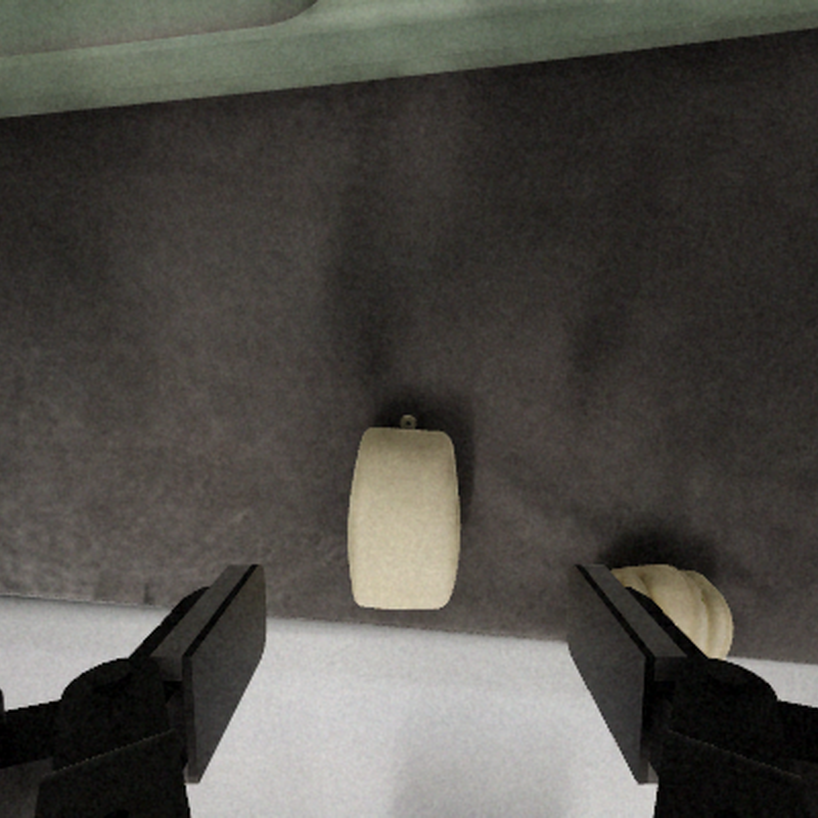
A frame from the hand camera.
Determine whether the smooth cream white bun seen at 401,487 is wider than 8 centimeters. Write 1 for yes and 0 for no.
0
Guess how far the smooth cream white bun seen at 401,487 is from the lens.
Estimated at 0.157 meters.
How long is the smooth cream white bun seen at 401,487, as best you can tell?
It's 0.065 meters long.
